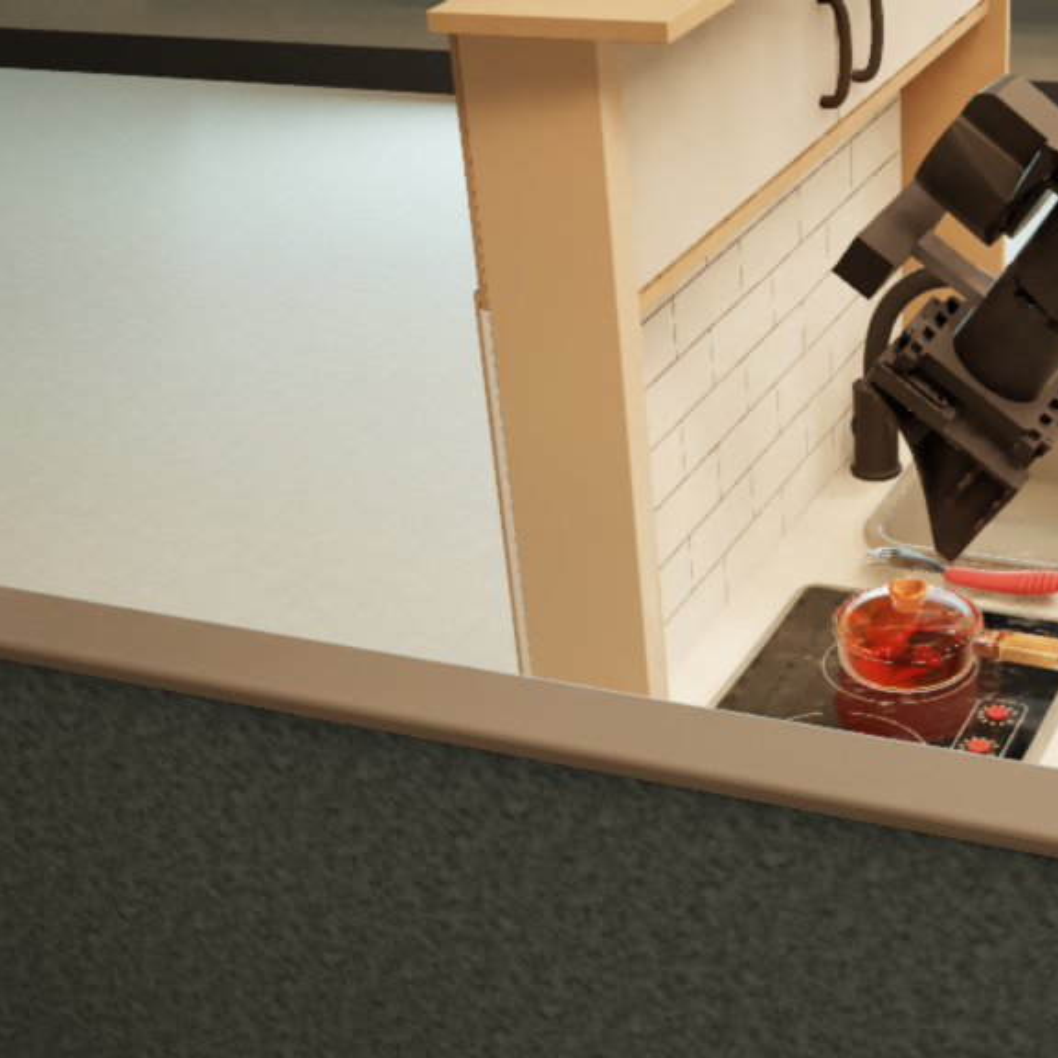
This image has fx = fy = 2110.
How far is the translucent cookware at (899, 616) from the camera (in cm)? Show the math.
Real span ~ 8.2 cm
Edge pixels: (837, 616), (979, 616)
Apparent span = 979 - 837 = 142 px
Distance = focal length * real span / apparent span = 2110 * 8.2 / 142 = 121.8 cm
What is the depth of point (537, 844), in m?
0.821
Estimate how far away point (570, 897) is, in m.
0.831
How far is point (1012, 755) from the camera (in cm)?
115.9
